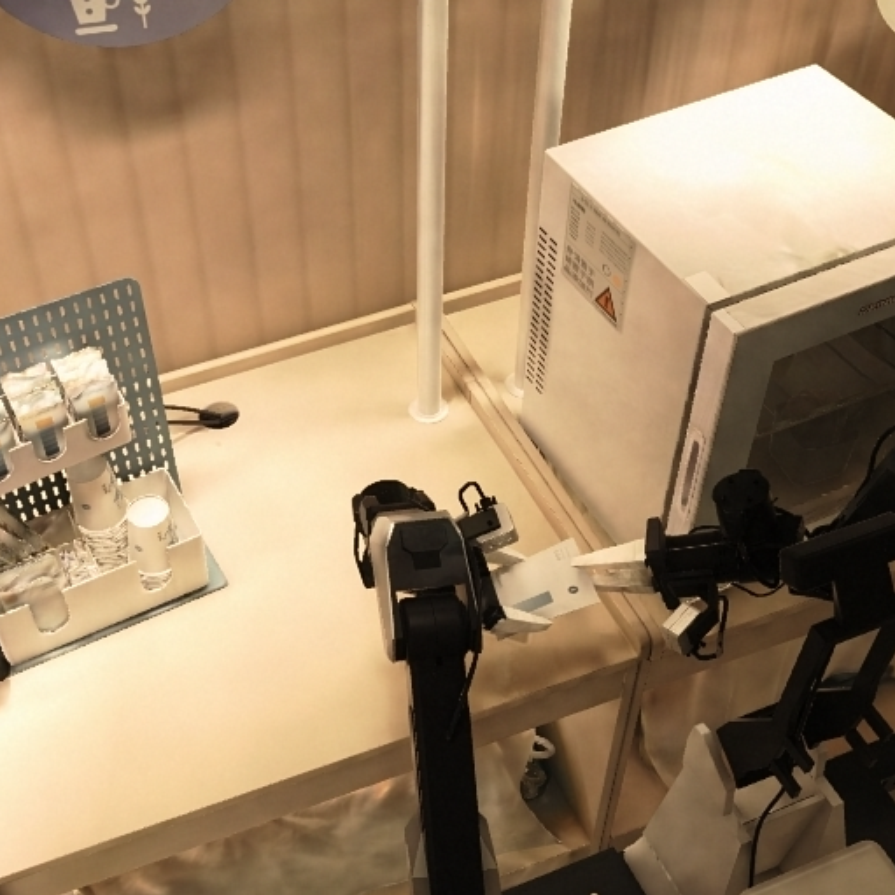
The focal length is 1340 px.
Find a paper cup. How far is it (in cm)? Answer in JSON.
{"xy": [153, 521], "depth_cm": 163.6}
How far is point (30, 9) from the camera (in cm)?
144.1
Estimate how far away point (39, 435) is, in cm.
149.1
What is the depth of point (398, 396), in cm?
194.9
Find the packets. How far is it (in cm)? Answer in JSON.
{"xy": [97, 417], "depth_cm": 151.4}
